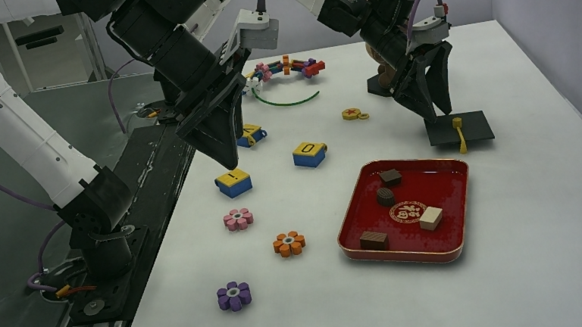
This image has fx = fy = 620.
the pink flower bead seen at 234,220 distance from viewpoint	949 millimeters
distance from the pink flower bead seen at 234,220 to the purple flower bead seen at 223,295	169 millimeters
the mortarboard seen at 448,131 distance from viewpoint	1064 millimeters
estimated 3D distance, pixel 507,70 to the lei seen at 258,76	540 millimeters
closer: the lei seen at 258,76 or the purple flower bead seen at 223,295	The purple flower bead
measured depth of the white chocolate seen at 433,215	868 millimeters
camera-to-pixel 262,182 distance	1065 millimeters
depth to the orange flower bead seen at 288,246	867 millimeters
